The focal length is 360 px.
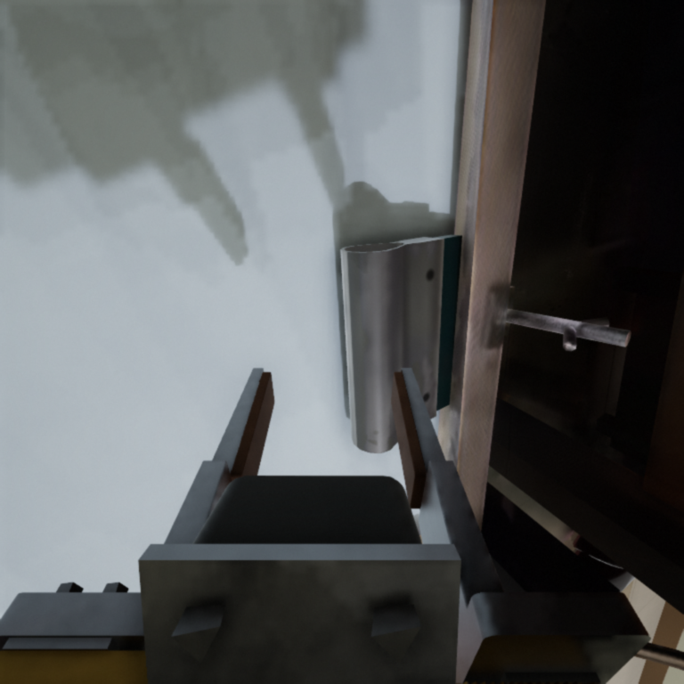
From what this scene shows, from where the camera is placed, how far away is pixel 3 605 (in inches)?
6.74

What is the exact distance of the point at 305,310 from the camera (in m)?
0.192

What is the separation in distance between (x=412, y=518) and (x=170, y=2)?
18.2 centimetres

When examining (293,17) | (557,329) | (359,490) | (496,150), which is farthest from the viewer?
(557,329)

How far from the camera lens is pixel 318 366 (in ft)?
0.677

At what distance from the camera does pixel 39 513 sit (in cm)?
16.6

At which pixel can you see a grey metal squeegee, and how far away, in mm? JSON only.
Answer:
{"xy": [379, 287], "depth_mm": 170}

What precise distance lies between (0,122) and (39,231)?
0.035 meters

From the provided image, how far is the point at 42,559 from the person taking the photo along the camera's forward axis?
0.173m

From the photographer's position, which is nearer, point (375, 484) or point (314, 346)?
point (375, 484)

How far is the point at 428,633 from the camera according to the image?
0.031m

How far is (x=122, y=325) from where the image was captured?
0.514 ft

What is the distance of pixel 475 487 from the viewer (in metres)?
0.263

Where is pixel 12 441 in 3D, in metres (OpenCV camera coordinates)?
(-0.138, 0.041, 0.152)

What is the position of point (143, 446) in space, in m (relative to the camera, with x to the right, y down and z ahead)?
(-0.096, 0.051, 0.177)

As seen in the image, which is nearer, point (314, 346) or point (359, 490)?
point (359, 490)

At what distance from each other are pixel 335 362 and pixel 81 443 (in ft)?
0.417

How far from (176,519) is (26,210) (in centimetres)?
12.8
